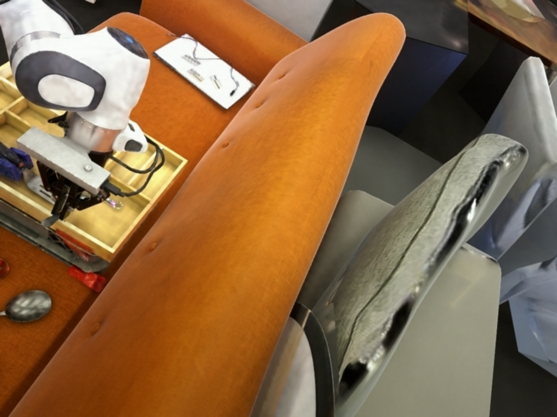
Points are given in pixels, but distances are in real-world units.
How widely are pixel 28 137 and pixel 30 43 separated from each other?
13.8 cm

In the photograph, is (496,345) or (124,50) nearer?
(124,50)

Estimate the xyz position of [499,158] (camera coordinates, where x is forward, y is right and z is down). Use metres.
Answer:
(0.836, 0.412, -0.093)

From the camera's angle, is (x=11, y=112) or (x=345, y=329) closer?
(x=345, y=329)

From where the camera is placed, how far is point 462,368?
0.974 metres

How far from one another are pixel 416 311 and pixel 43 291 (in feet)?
2.624

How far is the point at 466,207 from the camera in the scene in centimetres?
75.0

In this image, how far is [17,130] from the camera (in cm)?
95.4

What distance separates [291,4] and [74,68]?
1.161 meters

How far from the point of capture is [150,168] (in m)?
0.761

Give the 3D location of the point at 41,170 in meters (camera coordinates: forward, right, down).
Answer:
(0.771, -0.409, -0.065)

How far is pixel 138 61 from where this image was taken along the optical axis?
2.116 feet

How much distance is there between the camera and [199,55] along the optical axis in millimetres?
1523

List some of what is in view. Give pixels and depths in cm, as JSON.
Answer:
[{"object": "white board", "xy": [208, 64], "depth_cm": 151.4}, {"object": "silver serving spoon", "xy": [33, 301], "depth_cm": 89.8}]

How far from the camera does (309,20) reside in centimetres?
159.9

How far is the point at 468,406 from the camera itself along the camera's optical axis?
930mm

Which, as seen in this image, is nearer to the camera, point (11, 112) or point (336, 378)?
point (336, 378)

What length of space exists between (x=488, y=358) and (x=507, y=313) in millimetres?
1176
